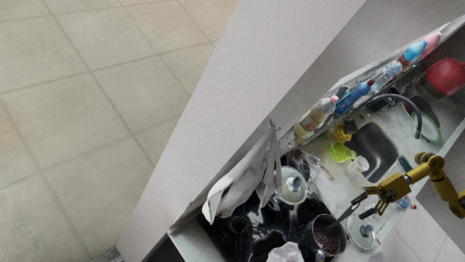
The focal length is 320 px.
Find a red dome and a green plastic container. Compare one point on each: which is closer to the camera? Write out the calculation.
Red dome: pixel (447, 76), depth ≈ 232.6 cm
Green plastic container: pixel (337, 148), depth ≈ 177.8 cm
Compare the depths: 177.8 < 232.6
Closer: green plastic container
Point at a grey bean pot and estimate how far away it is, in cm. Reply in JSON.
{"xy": [315, 240], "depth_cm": 123.2}
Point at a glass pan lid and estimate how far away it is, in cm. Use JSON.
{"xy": [365, 234], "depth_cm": 149.1}
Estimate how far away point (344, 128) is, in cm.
182.7
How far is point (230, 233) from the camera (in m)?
1.242
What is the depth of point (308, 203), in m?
1.487
